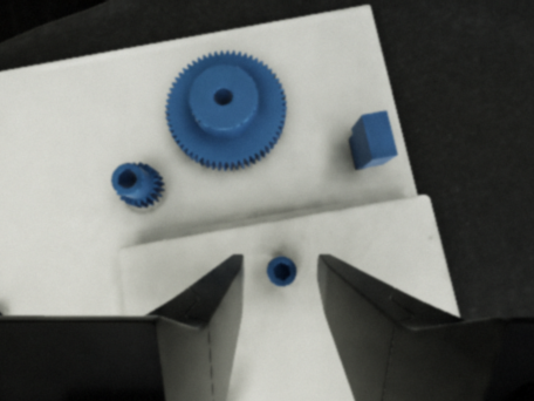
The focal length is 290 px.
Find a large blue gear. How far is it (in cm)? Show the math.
Location: (210, 116)
Edges: (166, 110), (285, 110)
Apparent size = 285 − 166 = 119 px
Physical size ≈ 6.1 cm
Depth = focal length × physical size ÷ apparent size = 290 × 6.1 ÷ 119 = 14.9 cm
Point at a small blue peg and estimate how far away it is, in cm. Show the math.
Location: (280, 267)
Edges: (281, 255), (281, 285)
Apparent size = 285 − 255 = 30 px
Physical size ≈ 1.2 cm
Depth = focal length × physical size ÷ apparent size = 290 × 1.2 ÷ 30 = 11.6 cm
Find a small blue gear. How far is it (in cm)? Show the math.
Location: (138, 184)
Edges: (112, 184), (165, 184)
Apparent size = 165 − 112 = 53 px
Physical size ≈ 2.7 cm
Depth = focal length × physical size ÷ apparent size = 290 × 2.7 ÷ 53 = 14.8 cm
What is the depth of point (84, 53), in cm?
17.3
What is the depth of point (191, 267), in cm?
13.6
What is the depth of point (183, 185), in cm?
15.5
